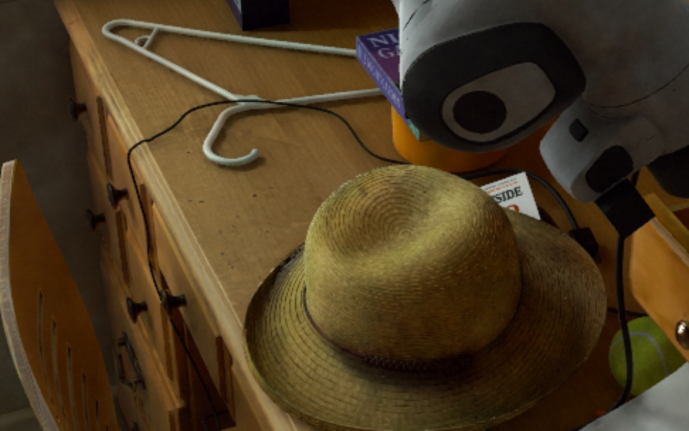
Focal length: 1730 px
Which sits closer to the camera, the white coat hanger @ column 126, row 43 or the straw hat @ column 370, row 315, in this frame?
straw hat
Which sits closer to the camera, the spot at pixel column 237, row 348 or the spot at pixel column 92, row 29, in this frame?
spot at pixel column 237, row 348
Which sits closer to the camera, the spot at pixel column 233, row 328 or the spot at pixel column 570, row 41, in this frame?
spot at pixel column 570, row 41
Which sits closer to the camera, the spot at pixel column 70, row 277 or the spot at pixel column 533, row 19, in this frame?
spot at pixel column 533, row 19
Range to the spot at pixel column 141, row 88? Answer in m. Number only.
1.80
